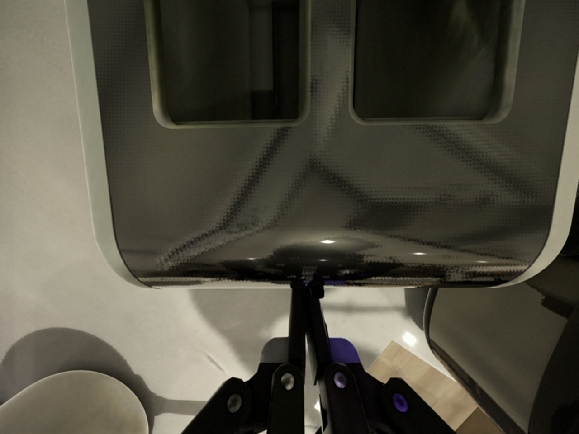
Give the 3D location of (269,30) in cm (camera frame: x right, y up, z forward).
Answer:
(-1.8, 17.1, 17.0)

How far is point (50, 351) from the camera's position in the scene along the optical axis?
0.903 feet

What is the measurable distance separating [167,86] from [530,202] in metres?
0.11

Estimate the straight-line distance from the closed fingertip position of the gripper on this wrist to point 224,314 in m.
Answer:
0.20

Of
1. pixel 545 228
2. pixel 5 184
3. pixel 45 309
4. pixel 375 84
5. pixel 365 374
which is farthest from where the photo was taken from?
pixel 45 309

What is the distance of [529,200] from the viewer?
5.2 cm

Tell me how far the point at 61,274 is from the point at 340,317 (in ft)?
1.30

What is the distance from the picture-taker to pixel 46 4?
0.22 m

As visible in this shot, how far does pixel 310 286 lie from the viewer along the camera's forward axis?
6.8cm

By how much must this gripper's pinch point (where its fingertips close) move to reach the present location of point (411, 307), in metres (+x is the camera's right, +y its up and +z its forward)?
(0.162, -0.078, 0.147)

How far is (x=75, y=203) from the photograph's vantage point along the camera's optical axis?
24.8cm

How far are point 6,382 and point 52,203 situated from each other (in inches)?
11.61

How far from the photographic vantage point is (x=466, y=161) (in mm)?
51

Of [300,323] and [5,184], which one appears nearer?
[300,323]

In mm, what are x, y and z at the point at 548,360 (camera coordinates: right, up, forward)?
(165, -91, 118)

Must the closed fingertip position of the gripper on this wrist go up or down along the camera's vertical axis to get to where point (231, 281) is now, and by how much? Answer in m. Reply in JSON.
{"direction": "up", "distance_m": 0.026}

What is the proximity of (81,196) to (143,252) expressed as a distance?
303mm

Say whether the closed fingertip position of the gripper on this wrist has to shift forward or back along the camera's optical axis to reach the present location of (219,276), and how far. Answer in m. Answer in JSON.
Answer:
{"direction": "back", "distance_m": 0.050}

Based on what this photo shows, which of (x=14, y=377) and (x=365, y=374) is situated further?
(x=14, y=377)

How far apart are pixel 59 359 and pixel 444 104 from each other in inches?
20.43

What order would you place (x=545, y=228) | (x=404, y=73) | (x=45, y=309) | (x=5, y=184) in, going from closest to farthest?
1. (x=545, y=228)
2. (x=404, y=73)
3. (x=5, y=184)
4. (x=45, y=309)

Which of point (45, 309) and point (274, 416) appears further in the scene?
point (45, 309)

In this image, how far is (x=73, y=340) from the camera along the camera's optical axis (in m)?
0.27

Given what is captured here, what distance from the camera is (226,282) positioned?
65 millimetres

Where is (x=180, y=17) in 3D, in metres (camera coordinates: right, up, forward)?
(-0.038, 0.070, 0.065)

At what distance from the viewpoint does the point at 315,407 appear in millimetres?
280

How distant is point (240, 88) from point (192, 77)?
0.08m
